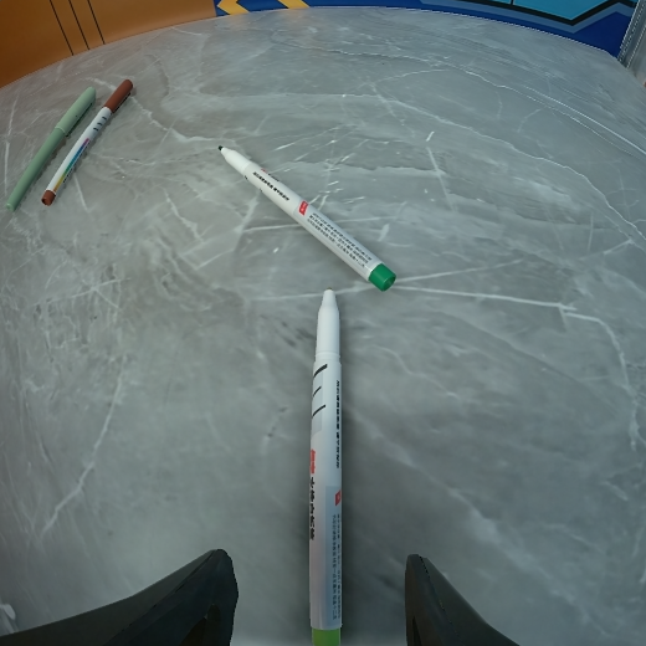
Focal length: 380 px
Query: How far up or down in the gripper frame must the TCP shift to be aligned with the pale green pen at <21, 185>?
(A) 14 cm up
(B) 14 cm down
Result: A
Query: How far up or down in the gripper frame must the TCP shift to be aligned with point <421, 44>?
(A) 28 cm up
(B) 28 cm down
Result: A
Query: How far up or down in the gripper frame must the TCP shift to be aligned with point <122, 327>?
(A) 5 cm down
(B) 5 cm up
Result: B
